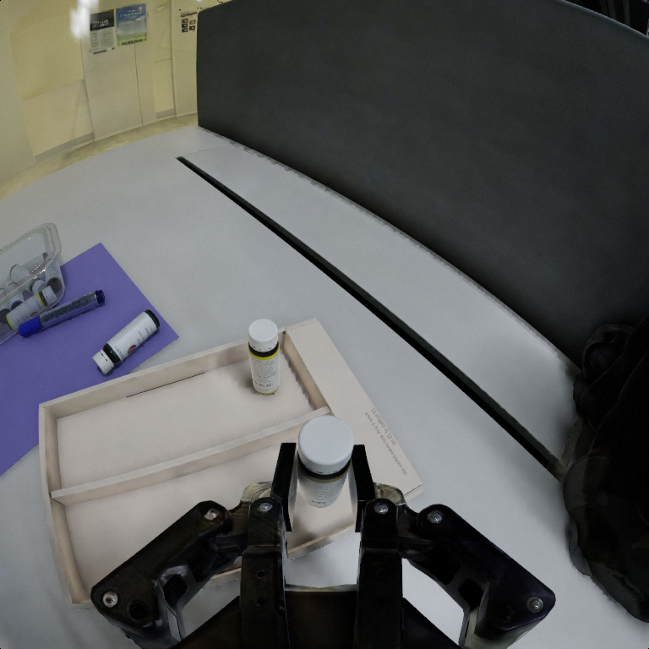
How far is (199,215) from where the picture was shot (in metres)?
0.458

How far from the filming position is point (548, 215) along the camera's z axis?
29.2cm

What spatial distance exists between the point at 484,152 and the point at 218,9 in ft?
2.552

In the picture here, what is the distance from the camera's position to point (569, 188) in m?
0.255

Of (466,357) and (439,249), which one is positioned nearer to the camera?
(466,357)

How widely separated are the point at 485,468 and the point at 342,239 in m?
0.346

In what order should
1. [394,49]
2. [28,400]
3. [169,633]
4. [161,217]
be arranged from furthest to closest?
[161,217], [394,49], [28,400], [169,633]

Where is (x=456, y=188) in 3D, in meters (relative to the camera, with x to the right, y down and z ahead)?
(0.178, -0.184, 0.373)

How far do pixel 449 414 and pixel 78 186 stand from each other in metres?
0.856

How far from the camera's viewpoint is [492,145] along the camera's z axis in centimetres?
30.3

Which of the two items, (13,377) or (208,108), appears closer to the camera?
(13,377)

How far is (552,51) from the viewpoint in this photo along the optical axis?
0.591 feet

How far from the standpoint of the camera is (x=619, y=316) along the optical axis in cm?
26.2

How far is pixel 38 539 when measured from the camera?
0.468ft

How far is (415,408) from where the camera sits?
0.912 ft

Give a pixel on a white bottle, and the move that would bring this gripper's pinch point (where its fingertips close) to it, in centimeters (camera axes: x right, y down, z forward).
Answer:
[141,322], offset (-18.1, -6.7, 13.5)

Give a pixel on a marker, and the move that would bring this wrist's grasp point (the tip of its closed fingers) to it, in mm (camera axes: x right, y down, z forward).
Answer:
[61,313], offset (-309, -78, 139)

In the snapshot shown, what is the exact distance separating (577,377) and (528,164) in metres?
0.271

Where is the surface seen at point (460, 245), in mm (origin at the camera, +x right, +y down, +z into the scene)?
(194, -113, 414)
